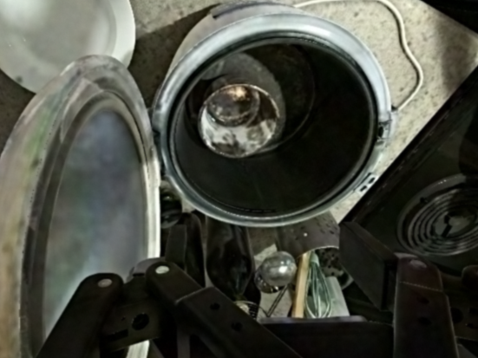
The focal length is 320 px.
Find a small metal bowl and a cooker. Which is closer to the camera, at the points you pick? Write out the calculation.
Small metal bowl: at (249, 110), depth ≈ 48.9 cm
Cooker: at (72, 139), depth ≈ 16.7 cm
Comparison: 16.7 < 48.9
Answer: cooker
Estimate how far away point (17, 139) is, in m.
0.134
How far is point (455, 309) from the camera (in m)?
0.104
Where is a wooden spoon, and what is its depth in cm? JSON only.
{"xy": [301, 273], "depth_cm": 50.9}
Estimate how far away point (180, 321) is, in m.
0.087
